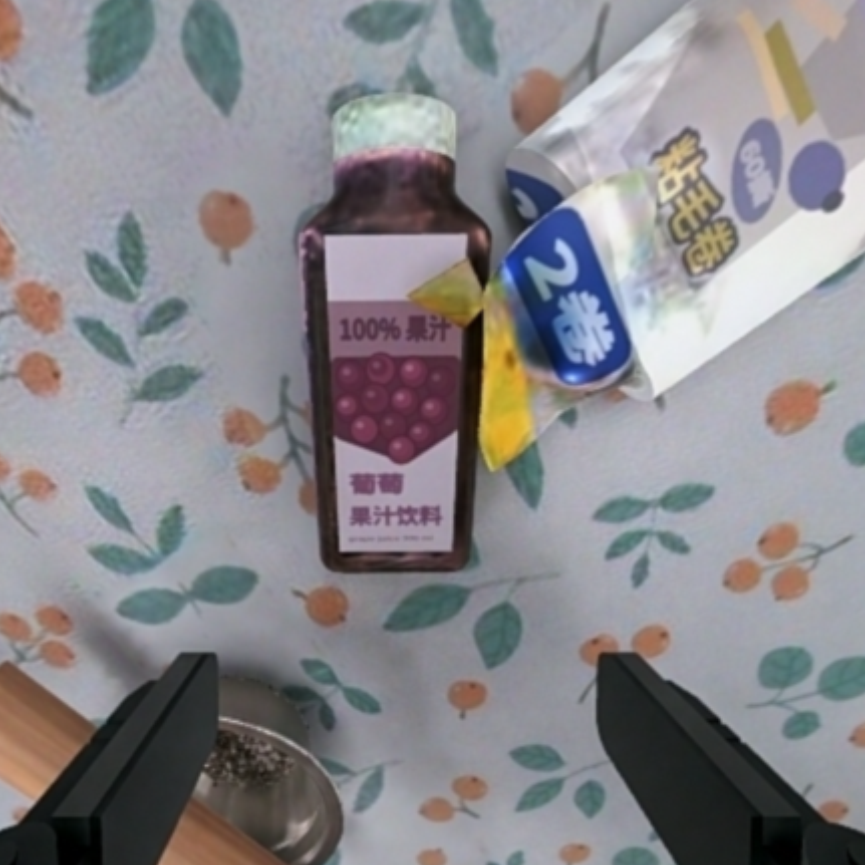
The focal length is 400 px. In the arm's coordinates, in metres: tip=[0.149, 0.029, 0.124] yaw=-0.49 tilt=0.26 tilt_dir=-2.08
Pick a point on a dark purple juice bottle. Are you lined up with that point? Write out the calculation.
Dark purple juice bottle: at (388, 510)
Where the gripper would land: (397, 532)
Offset right in the picture ≈ -0.003 m
Offset up in the picture ≈ 0.010 m
Picture right, in the arm's axes = (cos(yaw), sin(yaw)) = (cos(-0.49), sin(-0.49)) = (0.882, -0.471)
Picture up, in the arm's axes = (-sin(yaw), cos(yaw)) = (0.471, 0.882)
Move = offset right * picture right + offset up * picture up = -0.003 * (0.882, -0.471) + 0.010 * (0.471, 0.882) = (0.002, 0.010) m
Target = tip + move = (0.149, 0.029) + (0.002, 0.010) = (0.151, 0.039) m
Length of the move = sqrt(0.002^2 + 0.010^2) = 0.010 m
Lined up (within 0.02 m)? 0.010 < 0.02, so yes
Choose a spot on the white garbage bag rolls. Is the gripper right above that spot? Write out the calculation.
White garbage bag rolls: at (647, 221)
Where the gripper would land: (397, 532)
Offset right in the picture ≈ 0.068 m
Offset up in the picture ≈ 0.106 m
Picture right, in the arm's axes = (cos(yaw), sin(yaw)) = (cos(-0.49), sin(-0.49)) = (0.882, -0.471)
Picture up, in the arm's axes = (-sin(yaw), cos(yaw)) = (0.471, 0.882)
Move = offset right * picture right + offset up * picture up = 0.068 * (0.882, -0.471) + 0.106 * (0.471, 0.882) = (0.110, 0.061) m
Target = tip + move = (0.149, 0.029) + (0.110, 0.061) = (0.259, 0.090) m
Length of the move = sqrt(0.110^2 + 0.061^2) = 0.126 m
Lined up (within 0.02 m)? 0.126 >= 0.02, so no
